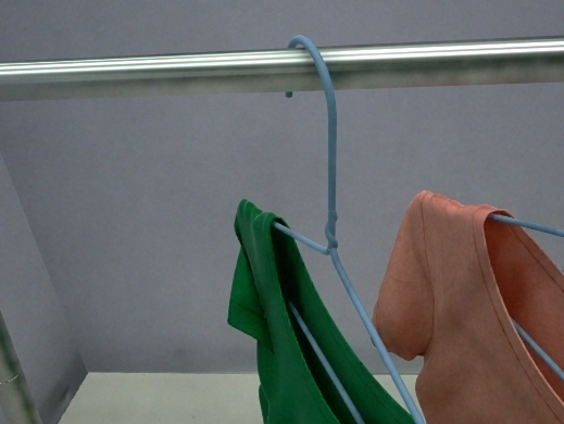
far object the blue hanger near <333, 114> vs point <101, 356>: Point <101, 356>.
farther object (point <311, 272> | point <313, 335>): Point <311, 272>.
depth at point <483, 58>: 22.3cm.
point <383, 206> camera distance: 67.9cm.
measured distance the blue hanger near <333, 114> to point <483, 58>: 6.6cm.
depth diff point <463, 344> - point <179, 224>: -28.9cm.
